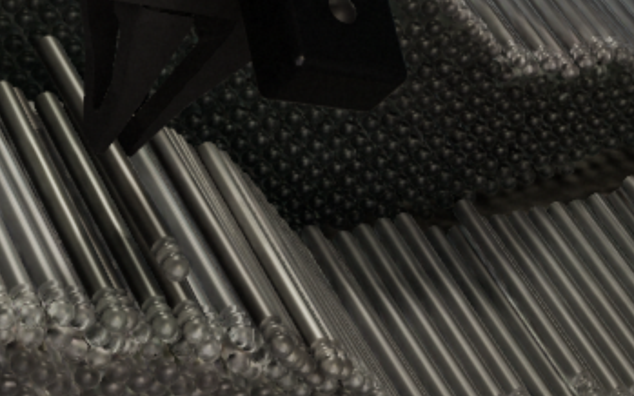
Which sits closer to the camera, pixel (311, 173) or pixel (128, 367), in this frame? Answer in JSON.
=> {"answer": "pixel (128, 367)"}
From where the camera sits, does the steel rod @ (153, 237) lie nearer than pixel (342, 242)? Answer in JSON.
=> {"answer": true}
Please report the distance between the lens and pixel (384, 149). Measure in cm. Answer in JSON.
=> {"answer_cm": 78.4}
